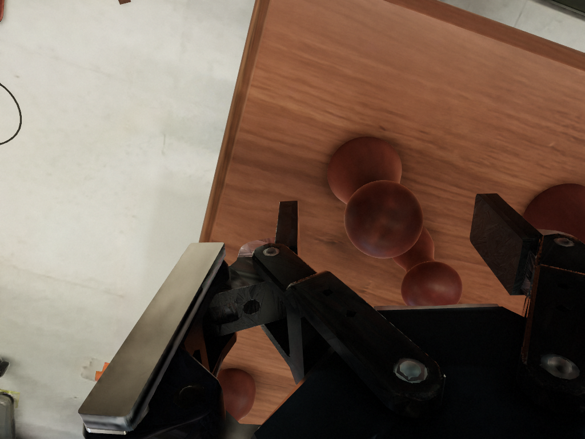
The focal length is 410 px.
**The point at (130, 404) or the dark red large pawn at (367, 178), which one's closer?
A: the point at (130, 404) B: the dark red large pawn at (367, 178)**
A: the point at (130, 404)

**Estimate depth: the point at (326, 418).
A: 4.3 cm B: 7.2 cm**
B: 7.2 cm

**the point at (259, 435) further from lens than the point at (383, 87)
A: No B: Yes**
A: No

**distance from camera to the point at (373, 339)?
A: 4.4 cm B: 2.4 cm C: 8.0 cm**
C: 8.0 cm

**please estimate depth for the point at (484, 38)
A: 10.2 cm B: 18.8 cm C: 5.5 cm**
B: 18.8 cm

